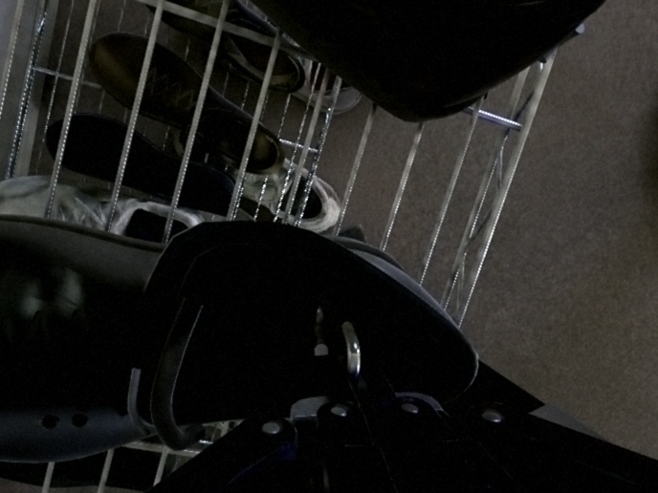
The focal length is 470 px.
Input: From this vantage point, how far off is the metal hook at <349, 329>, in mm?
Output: 154 mm
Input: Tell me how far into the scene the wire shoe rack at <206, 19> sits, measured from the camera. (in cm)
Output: 23.6 cm
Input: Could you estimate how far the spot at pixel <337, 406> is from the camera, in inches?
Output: 4.8 in
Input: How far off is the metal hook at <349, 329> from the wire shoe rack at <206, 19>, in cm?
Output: 17.7 cm
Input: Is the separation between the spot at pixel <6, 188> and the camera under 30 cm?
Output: no
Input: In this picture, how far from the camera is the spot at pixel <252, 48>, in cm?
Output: 61.8 cm
